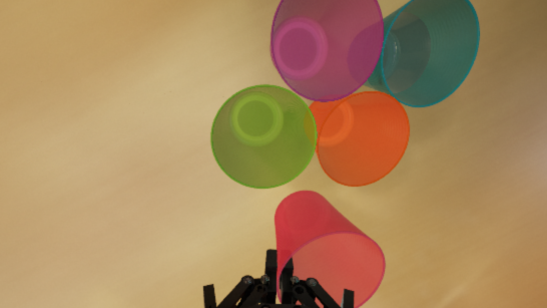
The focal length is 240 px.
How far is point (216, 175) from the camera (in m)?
0.258
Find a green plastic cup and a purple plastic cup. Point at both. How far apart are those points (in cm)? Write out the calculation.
Green plastic cup: at (266, 135), depth ≈ 25.2 cm
Purple plastic cup: at (327, 42), depth ≈ 22.5 cm
Offset across the image ≈ 10.0 cm
Depth offset = 25.2 − 22.5 = 2.7 cm
Distance = √(offset across the image² + depth offset²) = √(10.0² + 2.7²) = 10.4 cm
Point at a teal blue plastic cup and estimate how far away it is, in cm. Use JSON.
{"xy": [441, 62], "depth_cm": 20.0}
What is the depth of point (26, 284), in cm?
26.5
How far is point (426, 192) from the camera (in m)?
0.318
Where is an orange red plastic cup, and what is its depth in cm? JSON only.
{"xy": [363, 152], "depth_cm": 23.1}
